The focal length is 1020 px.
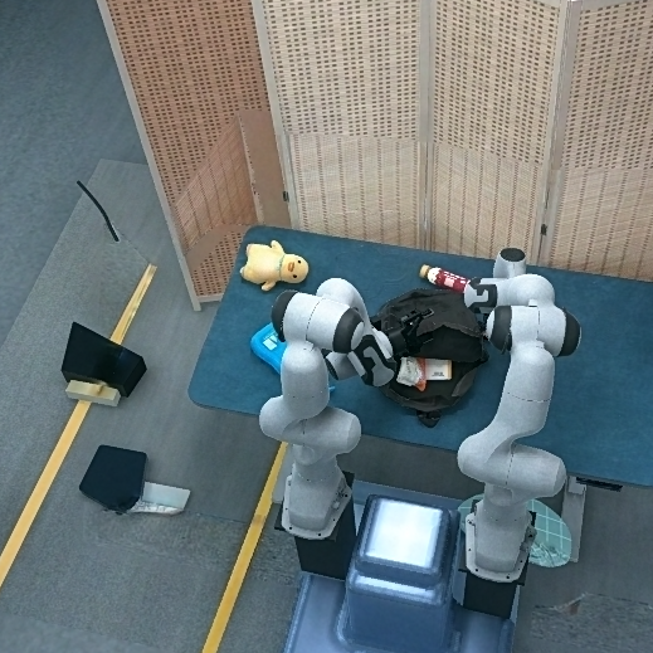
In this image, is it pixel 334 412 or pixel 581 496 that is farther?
pixel 581 496

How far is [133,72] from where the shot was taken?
326.5cm

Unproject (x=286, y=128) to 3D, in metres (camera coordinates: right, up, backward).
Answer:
(-0.122, 0.600, -3.096)

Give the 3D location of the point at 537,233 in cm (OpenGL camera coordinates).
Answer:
(66.2, 29.2, -319.4)

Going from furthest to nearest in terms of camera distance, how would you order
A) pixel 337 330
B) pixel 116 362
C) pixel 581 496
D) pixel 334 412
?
pixel 116 362 > pixel 581 496 > pixel 334 412 > pixel 337 330

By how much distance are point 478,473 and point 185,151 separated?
1.70 m

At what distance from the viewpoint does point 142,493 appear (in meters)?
3.67

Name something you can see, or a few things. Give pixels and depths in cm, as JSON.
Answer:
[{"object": "dark square slab", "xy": [125, 493], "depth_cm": 364.6}, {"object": "yellow plush toy", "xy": [262, 256], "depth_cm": 319.5}, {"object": "black angular box", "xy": [89, 364], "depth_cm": 393.1}]

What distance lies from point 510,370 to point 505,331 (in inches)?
3.57

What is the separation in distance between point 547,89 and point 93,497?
2097 millimetres

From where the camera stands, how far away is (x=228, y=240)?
12.742 feet

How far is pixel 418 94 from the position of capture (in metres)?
3.04

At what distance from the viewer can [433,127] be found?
3.13 metres

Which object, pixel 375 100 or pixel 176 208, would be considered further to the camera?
pixel 176 208

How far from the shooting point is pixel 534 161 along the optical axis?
2.98 metres

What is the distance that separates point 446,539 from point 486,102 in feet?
4.04

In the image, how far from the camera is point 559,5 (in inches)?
99.64

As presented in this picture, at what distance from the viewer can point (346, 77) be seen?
2961 mm
